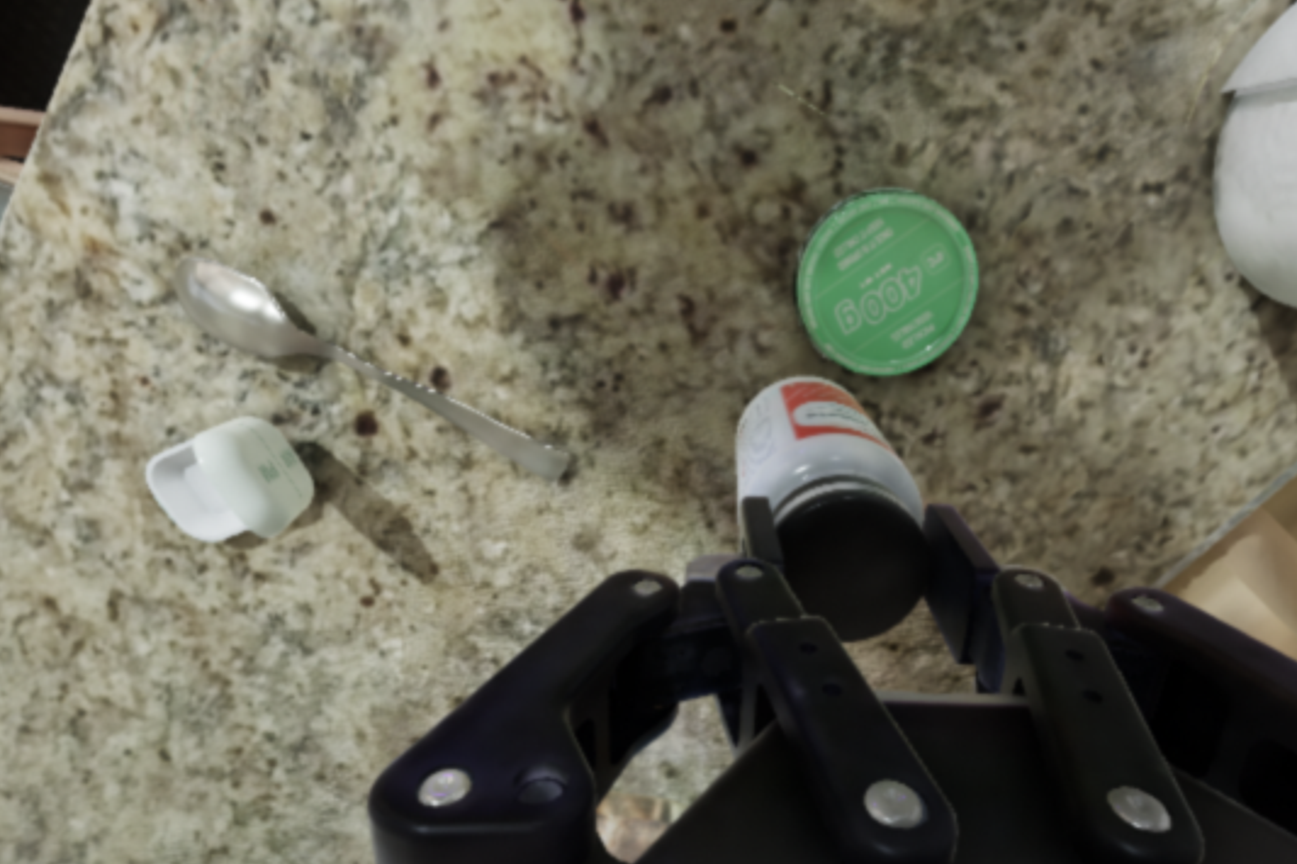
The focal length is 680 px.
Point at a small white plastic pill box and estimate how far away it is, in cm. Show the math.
Location: (256, 495)
Edge pixels: (203, 430), (255, 534)
Size in the image = √((255 − 203)² + (534 − 430)²) = 116 px
Actual size ≈ 4.1 cm
Depth = focal length × actual size / size in the image = 680 × 4.1 / 116 = 24.0 cm
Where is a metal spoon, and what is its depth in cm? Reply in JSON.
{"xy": [217, 310], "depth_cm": 26.7}
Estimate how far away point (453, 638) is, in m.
0.34
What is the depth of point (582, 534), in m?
0.32
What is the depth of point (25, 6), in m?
1.06
